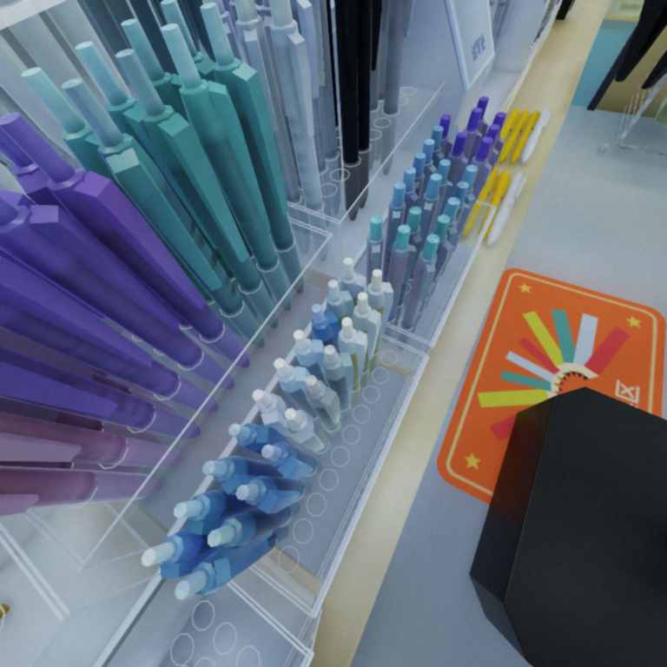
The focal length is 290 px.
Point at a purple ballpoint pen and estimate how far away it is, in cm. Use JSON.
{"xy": [42, 224], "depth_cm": 6.7}
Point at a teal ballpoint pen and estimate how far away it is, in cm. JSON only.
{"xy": [195, 174], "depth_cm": 9.2}
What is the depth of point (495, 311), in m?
1.160
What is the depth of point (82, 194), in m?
0.071
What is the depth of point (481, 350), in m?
1.089
